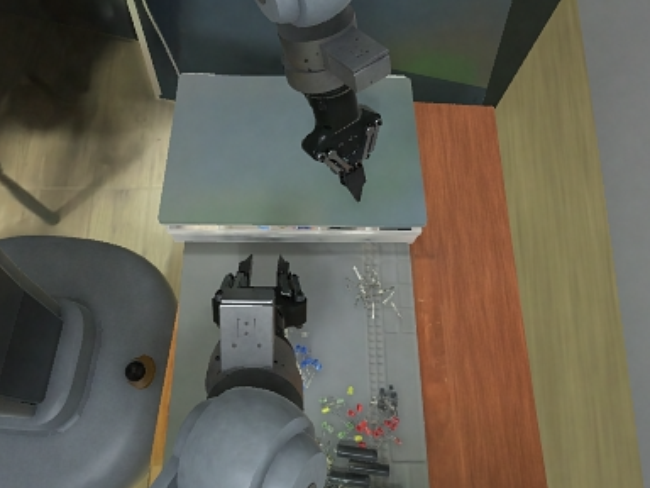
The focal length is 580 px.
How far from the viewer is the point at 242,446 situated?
1.201 ft

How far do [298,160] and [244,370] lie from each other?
37.0 cm

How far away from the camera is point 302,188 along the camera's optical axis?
2.382 feet

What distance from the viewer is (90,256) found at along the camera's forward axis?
1234 millimetres

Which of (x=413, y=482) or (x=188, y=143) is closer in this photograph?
(x=413, y=482)

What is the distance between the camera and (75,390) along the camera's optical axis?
1.09 meters

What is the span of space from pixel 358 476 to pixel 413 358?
0.15m

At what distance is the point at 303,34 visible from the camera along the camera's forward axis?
52.1 centimetres

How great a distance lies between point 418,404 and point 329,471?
0.13m

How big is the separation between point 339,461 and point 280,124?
424mm

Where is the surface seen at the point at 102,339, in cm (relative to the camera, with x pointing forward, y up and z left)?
(117.3, -18.9, 45.1)

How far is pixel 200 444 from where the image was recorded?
0.38 metres

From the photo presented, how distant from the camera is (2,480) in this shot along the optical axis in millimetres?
1089

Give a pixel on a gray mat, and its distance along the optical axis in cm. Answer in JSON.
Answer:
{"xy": [347, 358], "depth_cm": 72.9}

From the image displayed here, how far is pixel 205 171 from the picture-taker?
0.73 m

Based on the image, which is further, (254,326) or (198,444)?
(254,326)

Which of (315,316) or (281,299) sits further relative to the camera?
(315,316)

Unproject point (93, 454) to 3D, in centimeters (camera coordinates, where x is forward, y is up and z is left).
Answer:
(111.1, -39.2, 43.7)
